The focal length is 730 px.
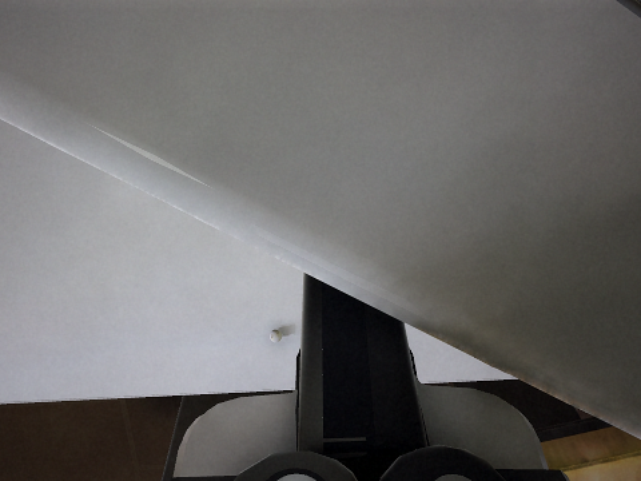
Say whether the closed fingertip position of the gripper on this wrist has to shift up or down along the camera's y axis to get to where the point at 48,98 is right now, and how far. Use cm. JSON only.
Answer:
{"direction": "up", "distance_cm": 2.0}

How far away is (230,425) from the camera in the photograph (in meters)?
0.072

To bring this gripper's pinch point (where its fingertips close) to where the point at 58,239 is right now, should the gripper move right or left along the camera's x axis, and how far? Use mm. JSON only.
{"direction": "left", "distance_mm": 147}

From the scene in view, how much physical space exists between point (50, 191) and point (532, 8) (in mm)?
363

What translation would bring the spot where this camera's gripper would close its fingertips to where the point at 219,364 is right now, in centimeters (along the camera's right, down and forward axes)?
(-6.4, 6.5, 32.6)

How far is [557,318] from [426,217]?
0.018 meters

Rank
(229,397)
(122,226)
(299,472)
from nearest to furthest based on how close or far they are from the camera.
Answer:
(299,472), (122,226), (229,397)

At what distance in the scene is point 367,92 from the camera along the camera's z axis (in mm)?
63

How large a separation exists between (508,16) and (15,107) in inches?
1.68

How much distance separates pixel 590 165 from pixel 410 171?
0.054ft

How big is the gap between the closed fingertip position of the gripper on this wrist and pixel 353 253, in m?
0.035

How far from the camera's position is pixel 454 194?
6.7cm

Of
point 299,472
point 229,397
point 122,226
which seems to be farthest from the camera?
point 229,397

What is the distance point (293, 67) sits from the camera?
6.2 centimetres

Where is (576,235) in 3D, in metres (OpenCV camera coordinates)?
(0.024, 0.000, 0.069)

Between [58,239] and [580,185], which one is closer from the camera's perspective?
[580,185]

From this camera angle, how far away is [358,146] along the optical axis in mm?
65

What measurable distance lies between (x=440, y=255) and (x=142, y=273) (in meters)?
0.354

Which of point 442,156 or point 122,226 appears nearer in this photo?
point 442,156

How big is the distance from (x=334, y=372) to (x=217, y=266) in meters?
0.336

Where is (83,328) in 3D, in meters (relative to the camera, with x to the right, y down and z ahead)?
(-0.136, 0.050, 0.417)

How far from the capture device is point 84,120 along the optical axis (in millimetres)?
63

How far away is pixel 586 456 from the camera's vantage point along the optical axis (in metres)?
0.467

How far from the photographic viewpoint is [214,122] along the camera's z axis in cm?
6.3

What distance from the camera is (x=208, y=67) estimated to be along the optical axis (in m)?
0.061

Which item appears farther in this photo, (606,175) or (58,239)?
(58,239)

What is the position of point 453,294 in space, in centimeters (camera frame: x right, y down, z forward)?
(1.3, 0.5, 7.1)
